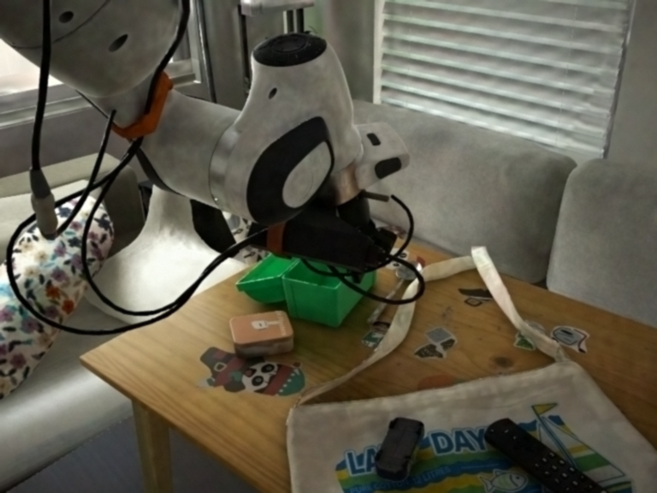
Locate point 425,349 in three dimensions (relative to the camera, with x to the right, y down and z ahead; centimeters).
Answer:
(11.7, 12.5, 83.1)

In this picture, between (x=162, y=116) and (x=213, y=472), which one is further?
(x=213, y=472)

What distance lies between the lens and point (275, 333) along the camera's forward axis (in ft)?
2.705

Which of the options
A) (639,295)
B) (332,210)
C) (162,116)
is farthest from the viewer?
(639,295)

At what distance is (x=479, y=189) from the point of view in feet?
6.460

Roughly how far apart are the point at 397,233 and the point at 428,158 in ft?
0.811

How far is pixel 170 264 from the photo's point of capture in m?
1.735

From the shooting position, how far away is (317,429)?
0.694m

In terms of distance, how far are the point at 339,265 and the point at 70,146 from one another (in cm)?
188.4

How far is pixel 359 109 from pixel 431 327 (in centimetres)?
156.2

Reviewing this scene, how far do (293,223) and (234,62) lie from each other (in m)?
2.067

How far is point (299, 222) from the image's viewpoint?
2.367 feet

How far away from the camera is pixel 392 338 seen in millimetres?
828

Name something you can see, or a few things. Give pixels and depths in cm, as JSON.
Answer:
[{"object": "dark remote", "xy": [525, 444], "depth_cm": 65.8}]

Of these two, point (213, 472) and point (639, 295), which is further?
point (639, 295)

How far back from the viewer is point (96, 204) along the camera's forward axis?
679mm

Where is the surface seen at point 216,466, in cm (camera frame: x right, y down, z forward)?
(-22.4, 43.7, 137.0)

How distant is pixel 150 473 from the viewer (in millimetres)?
901
